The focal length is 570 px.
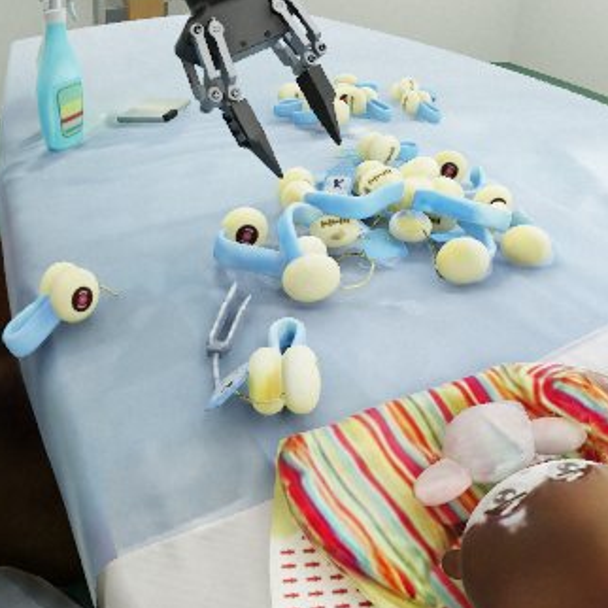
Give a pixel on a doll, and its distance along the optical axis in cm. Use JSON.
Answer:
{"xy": [556, 533], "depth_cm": 20.2}

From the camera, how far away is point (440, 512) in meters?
0.28

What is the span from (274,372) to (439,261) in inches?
8.28

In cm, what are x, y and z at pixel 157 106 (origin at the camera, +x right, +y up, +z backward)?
(-26.7, 33.5, -94.6)

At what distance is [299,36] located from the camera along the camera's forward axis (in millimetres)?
373

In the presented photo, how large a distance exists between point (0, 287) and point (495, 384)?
0.96m

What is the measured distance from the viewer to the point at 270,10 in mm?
368

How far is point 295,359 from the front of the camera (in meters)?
0.35

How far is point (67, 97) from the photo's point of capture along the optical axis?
2.504 ft

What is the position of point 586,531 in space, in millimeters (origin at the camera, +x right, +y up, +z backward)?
(109, -93, -197)

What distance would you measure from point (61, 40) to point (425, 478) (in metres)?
0.77

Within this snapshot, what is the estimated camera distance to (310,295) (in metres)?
0.46

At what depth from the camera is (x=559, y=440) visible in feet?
0.87

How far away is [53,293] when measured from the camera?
16.85 inches
